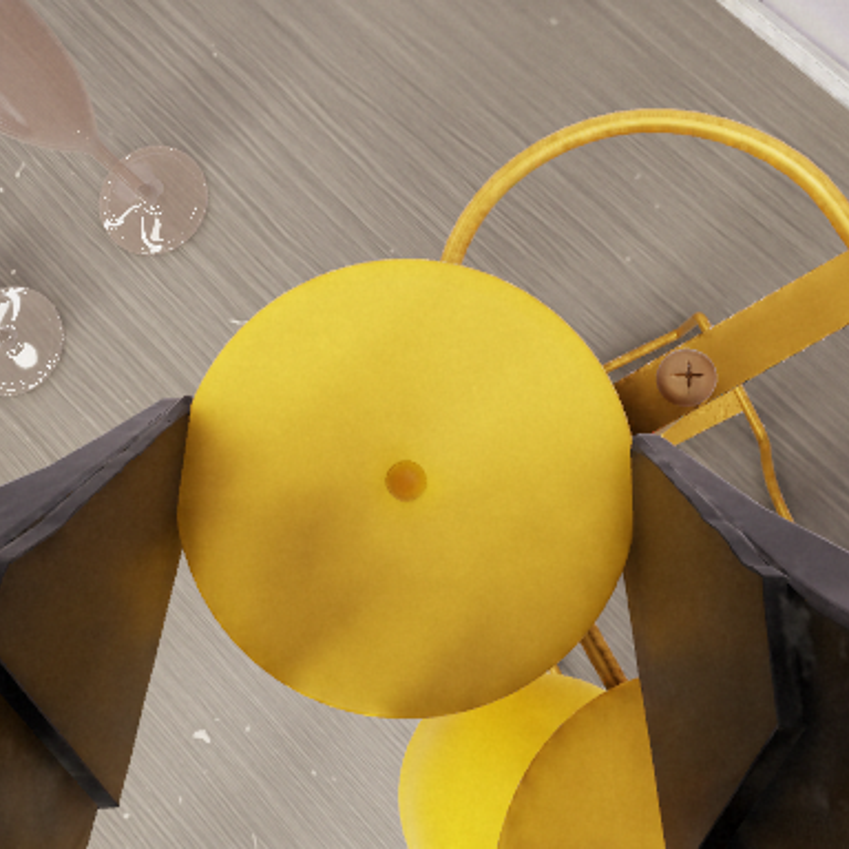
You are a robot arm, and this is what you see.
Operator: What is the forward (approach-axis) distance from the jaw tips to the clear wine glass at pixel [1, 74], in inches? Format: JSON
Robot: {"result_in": 8.8}
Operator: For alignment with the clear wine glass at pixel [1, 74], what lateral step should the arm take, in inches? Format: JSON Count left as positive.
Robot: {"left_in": 6.9}
